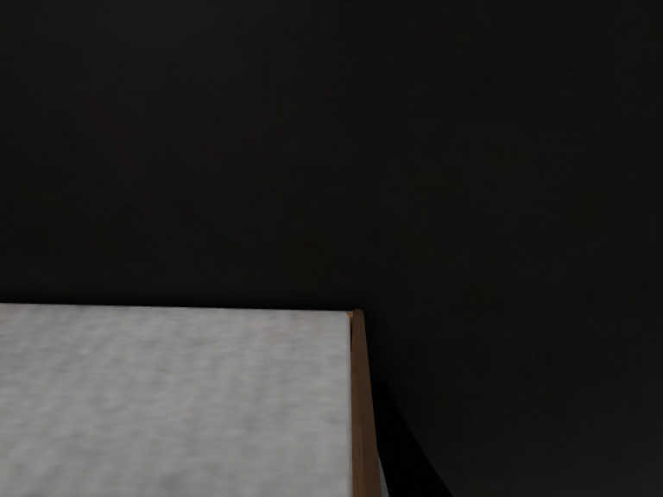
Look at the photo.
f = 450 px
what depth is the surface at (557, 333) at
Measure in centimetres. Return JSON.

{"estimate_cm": 11.0}

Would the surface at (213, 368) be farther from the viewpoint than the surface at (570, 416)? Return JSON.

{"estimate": false}

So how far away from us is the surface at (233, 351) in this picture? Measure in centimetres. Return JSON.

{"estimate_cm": 9.4}

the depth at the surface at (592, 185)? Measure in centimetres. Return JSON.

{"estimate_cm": 8.9}

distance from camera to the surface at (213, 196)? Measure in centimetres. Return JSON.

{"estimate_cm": 9.2}

